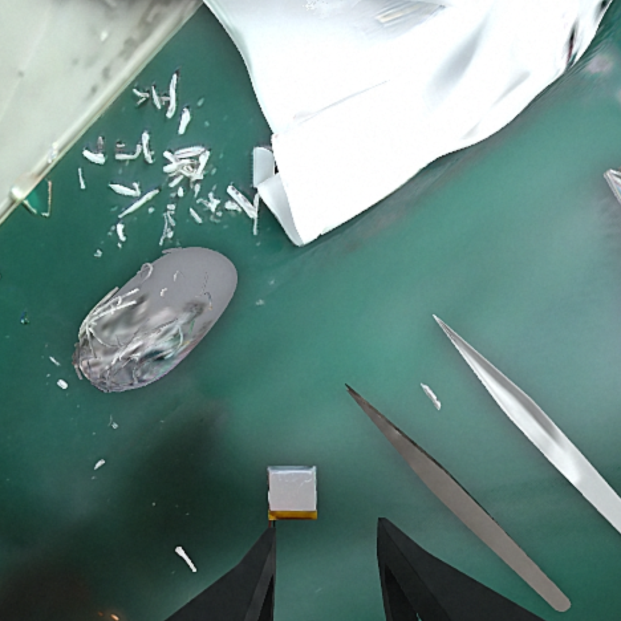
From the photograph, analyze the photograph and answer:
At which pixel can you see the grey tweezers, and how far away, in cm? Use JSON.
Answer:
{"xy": [423, 469], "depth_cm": 17.0}

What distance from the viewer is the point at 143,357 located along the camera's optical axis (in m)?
0.152

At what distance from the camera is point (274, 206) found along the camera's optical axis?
0.148 meters

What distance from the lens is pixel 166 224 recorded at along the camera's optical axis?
156 millimetres

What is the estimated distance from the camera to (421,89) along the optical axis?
142 millimetres

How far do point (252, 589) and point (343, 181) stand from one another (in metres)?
0.117

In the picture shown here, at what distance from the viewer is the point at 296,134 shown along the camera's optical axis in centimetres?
13.8

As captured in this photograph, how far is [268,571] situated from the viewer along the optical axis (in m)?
0.130

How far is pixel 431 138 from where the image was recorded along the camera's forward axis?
14.6cm

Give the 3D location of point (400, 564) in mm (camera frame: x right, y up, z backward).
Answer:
(24, -68, -123)

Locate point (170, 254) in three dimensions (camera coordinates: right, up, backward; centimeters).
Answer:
(-4.8, 1.9, -15.5)

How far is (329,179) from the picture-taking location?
5.70 inches

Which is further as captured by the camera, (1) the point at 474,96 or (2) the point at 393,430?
(2) the point at 393,430

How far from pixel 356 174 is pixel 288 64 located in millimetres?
41

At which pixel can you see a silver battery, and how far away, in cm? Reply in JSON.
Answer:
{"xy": [295, 488], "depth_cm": 17.4}

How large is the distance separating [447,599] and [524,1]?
0.157 m

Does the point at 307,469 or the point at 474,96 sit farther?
the point at 307,469

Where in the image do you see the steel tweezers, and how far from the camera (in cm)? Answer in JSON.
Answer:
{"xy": [527, 423], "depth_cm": 16.7}

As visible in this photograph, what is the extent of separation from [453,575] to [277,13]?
165mm
